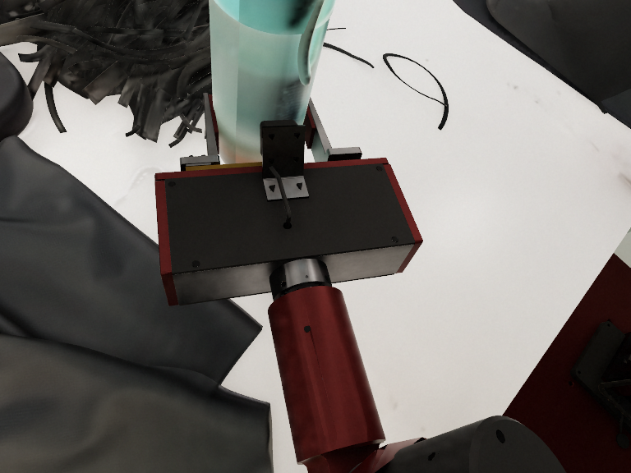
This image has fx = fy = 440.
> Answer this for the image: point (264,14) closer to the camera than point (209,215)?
Yep.
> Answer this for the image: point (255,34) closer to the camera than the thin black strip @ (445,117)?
Yep.
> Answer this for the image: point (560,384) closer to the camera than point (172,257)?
Nope.
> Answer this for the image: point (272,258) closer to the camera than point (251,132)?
Yep.
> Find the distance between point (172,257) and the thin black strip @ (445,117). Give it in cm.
Around 47.0 centimetres.
